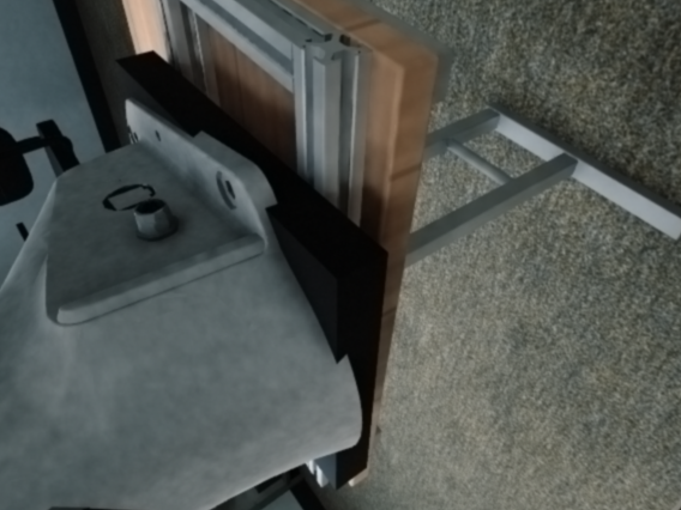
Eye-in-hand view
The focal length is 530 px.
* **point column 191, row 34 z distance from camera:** 0.289 m
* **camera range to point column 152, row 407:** 0.185 m
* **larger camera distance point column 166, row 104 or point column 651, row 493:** point column 651, row 493
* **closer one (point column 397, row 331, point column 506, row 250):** point column 506, row 250
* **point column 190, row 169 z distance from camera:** 0.246 m
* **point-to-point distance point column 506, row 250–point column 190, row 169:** 0.756 m
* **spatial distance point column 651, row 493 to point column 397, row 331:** 0.645 m
